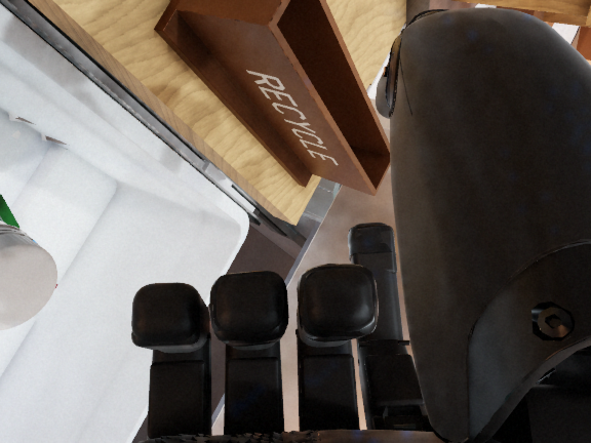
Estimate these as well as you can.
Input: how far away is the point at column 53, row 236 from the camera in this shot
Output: Around 16.7 in
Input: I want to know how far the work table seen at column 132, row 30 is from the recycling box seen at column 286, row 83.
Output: Around 2.2 in
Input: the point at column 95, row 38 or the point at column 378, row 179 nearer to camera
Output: The point at column 95, row 38
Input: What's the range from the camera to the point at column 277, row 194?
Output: Around 10.4 in
